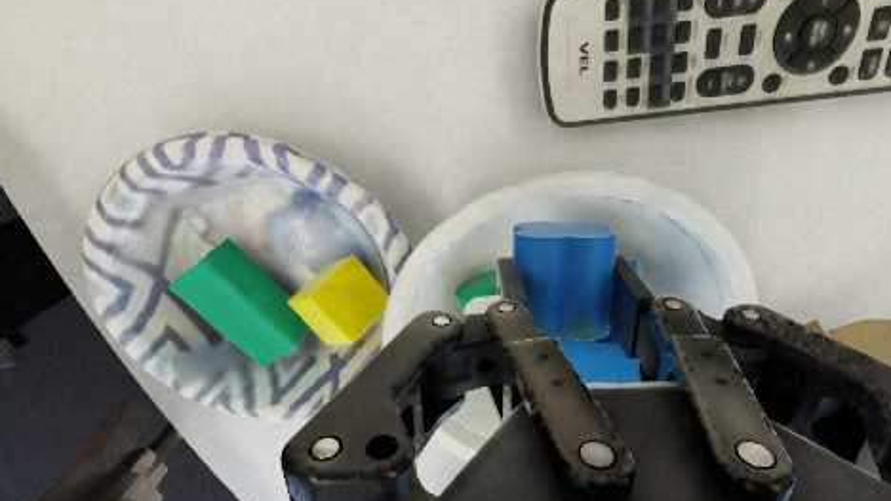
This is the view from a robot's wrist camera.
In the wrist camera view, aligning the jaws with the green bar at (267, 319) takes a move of 133 mm to the left and 40 mm down.
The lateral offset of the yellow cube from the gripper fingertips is 93 mm to the left.
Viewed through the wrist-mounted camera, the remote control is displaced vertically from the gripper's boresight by 90 mm up.
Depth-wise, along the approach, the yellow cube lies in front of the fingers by 25 mm.
